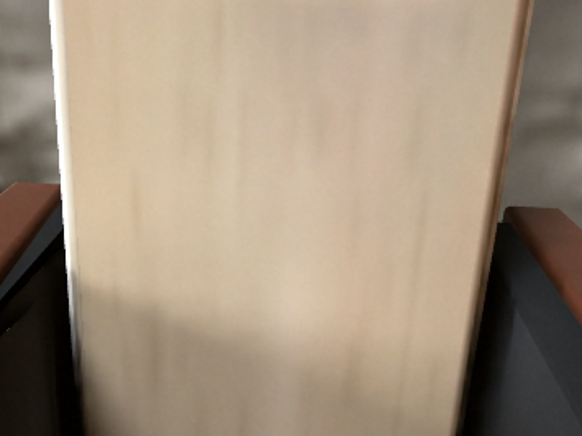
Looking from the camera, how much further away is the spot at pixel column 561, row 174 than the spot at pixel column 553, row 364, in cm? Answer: 6.1 cm
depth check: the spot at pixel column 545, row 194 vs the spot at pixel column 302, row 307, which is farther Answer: The spot at pixel column 545, row 194
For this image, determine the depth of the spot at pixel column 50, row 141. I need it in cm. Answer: 10.1 cm
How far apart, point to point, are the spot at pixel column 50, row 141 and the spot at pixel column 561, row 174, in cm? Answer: 6.5 cm
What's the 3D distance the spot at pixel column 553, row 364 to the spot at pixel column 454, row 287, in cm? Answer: 0.7 cm
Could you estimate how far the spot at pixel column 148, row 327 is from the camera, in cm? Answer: 4.8 cm
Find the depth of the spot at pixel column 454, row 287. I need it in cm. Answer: 4.6 cm
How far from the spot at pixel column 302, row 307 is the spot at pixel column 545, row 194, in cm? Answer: 6.5 cm
